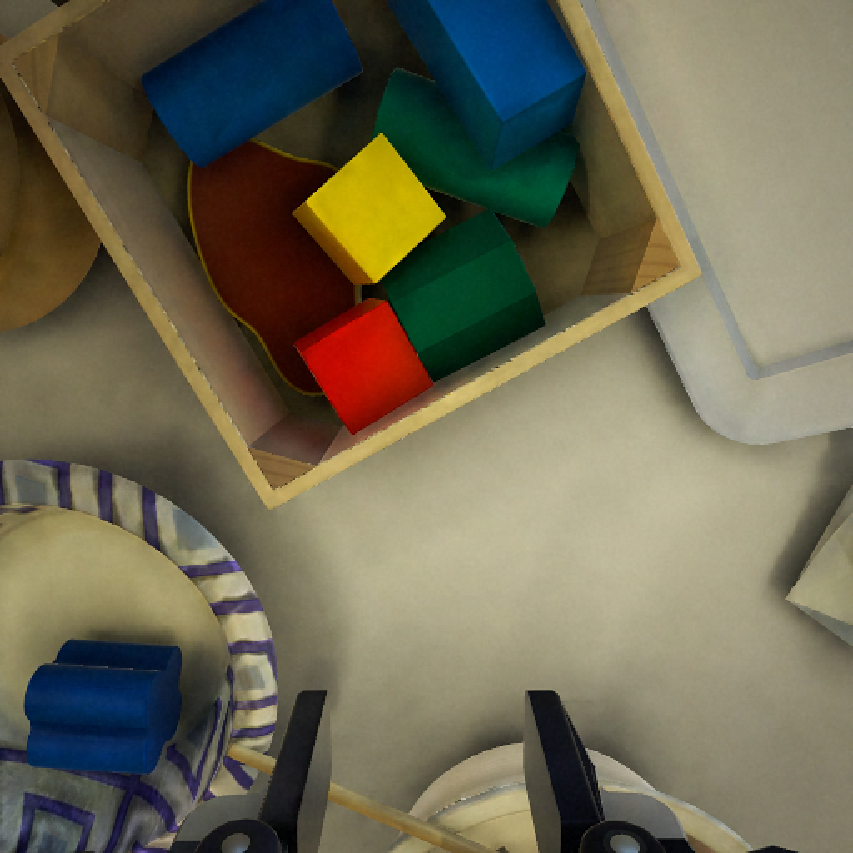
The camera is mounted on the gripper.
Which way should you move, and how far in each direction, so you point directly at the blue cylinder near (317, 59), in centimeters?
3.2 left; 15.7 up

If we only count the gripper's forward direction, how far is the blue block near (473, 62) from the fingertips, in centimeters?
5.0

Specify the displacement of the fingertips to the yellow block near (380, 190), resolved along the gripper's left-right, up-down and forward-back axes. In centimeters, please.
1.3 left; 11.9 up; 6.7 forward

From where the fingers are now, what move reaches the red block near (385, 377)? Give all three directions. In centimeters, please.
1.3 left; 6.7 up; 6.8 forward

Are my fingertips within 10 centimeters of the green curved block near (420, 114)?
Nope

